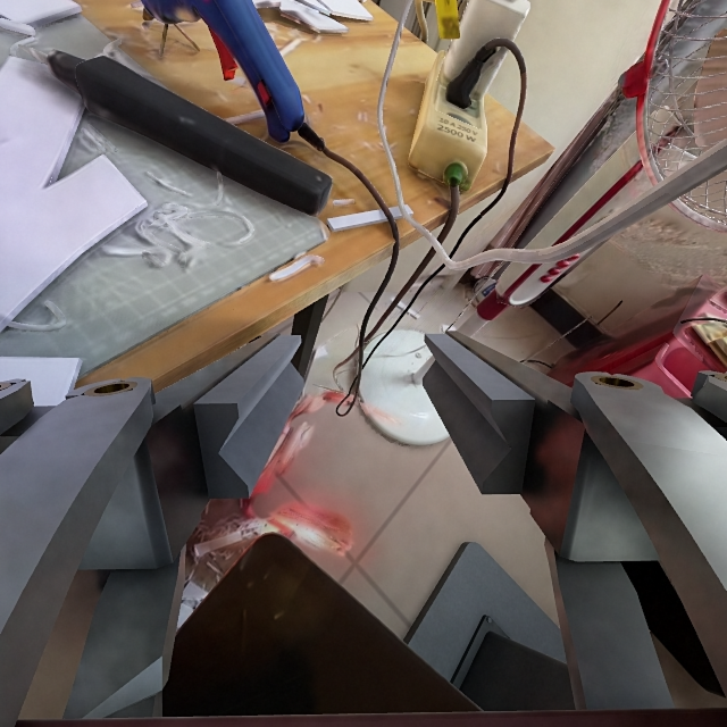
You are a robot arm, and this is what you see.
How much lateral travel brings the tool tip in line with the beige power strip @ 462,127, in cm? Relative to the jaws, the side-to-side position of the beige power strip @ 462,127 is 7.5 cm right.
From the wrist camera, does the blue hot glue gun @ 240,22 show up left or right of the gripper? To grasp the blue hot glue gun @ 240,22, the jaws have to slide left.
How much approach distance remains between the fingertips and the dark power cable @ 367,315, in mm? The fingertips would come level with the dark power cable @ 367,315 after a forward move of 138 mm.
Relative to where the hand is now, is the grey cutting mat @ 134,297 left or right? Aligning the TCP with the grey cutting mat @ 134,297 requires a shift to the left.
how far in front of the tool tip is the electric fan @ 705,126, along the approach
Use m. Depth-wise, along the approach, the electric fan @ 705,126 lies in front of the fingers by 0.217 m.
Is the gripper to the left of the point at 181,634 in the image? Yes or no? No
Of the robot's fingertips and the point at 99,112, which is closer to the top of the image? The point at 99,112 is closer to the top edge than the robot's fingertips.
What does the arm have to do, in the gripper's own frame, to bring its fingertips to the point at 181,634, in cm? Using the gripper's own axes, the move from the fingertips to the point at 181,634 is 18.0 cm left, 31.7 cm down and 12.0 cm forward.
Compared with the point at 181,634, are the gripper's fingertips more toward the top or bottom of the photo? The gripper's fingertips are nearer the top of the photo than the point at 181,634.
